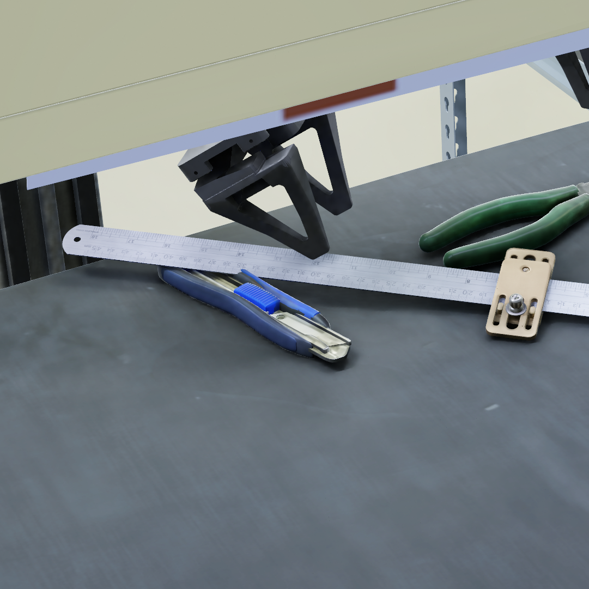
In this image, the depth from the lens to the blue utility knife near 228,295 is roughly 1.5m.
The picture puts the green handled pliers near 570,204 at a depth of 1.6m.
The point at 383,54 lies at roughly 0.7m from the camera.
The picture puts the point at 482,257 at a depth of 1.5m.
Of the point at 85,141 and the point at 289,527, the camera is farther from the point at 289,527.
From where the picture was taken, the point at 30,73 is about 0.6m away.
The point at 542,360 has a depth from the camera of 1.4m.
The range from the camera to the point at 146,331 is 1.5m.
